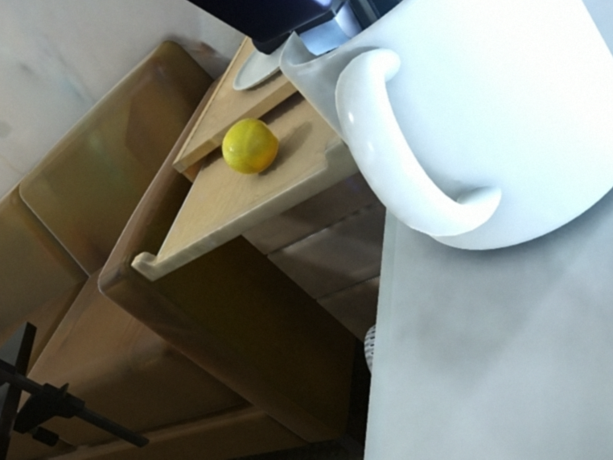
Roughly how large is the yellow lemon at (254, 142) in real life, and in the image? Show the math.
Physical size ≈ 6.6 cm
Opposite edges: (228, 164), (270, 130)
Apparent size = √((270 − 228)² + (164 − 130)²) = 54 px
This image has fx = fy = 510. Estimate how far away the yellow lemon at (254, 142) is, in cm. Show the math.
Depth = focal length × physical size / apparent size = 510 × 6.6 / 54 = 62.3 cm
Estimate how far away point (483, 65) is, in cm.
14.5
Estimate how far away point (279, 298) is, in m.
1.05
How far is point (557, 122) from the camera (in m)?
0.16
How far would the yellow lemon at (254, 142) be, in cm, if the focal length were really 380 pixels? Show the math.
Depth = focal length × physical size / apparent size = 380 × 6.6 / 54 = 46.4 cm
